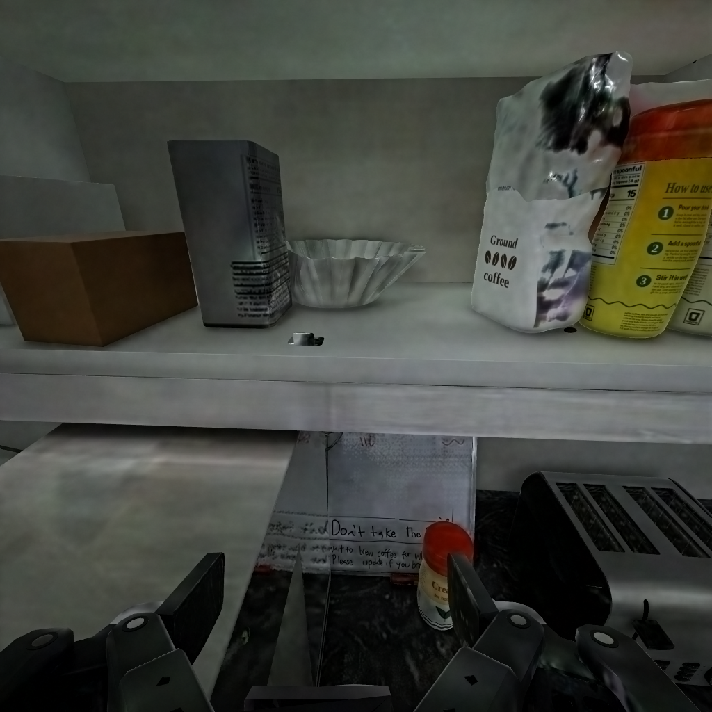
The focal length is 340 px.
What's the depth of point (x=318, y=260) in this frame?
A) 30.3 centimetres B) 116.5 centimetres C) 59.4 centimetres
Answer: A) 30.3 centimetres
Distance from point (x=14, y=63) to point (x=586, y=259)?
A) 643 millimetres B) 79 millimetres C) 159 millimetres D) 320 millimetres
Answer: A) 643 millimetres
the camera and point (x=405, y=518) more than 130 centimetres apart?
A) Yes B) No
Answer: B) No
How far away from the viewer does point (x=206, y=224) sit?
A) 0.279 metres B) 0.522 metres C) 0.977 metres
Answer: A) 0.279 metres
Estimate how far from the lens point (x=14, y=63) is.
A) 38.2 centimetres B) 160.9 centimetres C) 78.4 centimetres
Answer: A) 38.2 centimetres
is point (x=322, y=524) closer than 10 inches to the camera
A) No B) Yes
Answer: A) No
